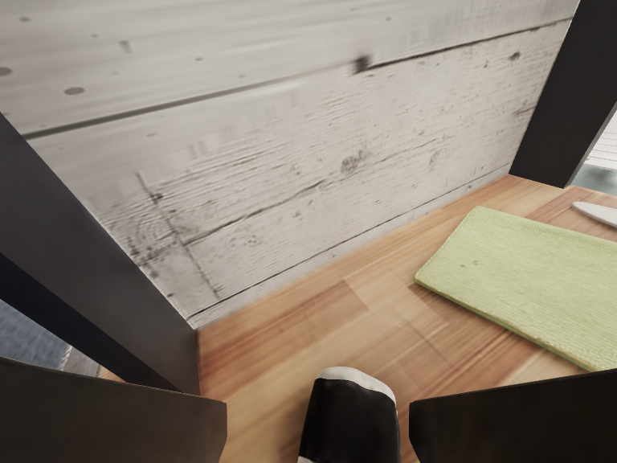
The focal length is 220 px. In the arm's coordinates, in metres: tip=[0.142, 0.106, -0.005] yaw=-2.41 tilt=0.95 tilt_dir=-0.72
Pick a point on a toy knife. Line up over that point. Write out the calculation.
Toy knife: pixel (601, 216)
Where the gripper would land: (323, 430)
Error right in the picture: about 0.206 m
Error up in the picture: about 0.116 m
Picture right, in the arm's axes = (cos(yaw), sin(yaw)) = (cos(-2.41), sin(-2.41)) = (-0.744, -0.668)
Picture up, in the arm's axes = (-sin(yaw), cos(yaw)) = (0.668, -0.744)
Move = error right * picture right + error up * picture up = 0.206 * (-0.744, -0.668) + 0.116 * (0.668, -0.744) = (-0.076, -0.224) m
Target = tip + move = (0.142, 0.106) + (-0.076, -0.224) = (0.066, -0.118) m
Distance to move = sqrt((-0.076)^2 + (-0.224)^2) = 0.237 m
Lined up before the move (within 0.02 m)? 0.237 >= 0.02, so no
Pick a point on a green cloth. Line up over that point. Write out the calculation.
Green cloth: pixel (578, 272)
Where the gripper would land: (323, 430)
Error right in the picture: about 0.151 m
Error up in the picture: about 0.070 m
Picture right, in the arm's axes = (cos(yaw), sin(yaw)) = (cos(-2.41), sin(-2.41)) = (-0.744, -0.668)
Picture up, in the arm's axes = (-sin(yaw), cos(yaw)) = (0.668, -0.744)
Move = error right * picture right + error up * picture up = 0.151 * (-0.744, -0.668) + 0.070 * (0.668, -0.744) = (-0.066, -0.153) m
Target = tip + move = (0.142, 0.106) + (-0.066, -0.153) = (0.076, -0.047) m
Distance to move = sqrt((-0.066)^2 + (-0.153)^2) = 0.167 m
Lined up before the move (within 0.02 m)? 0.167 >= 0.02, so no
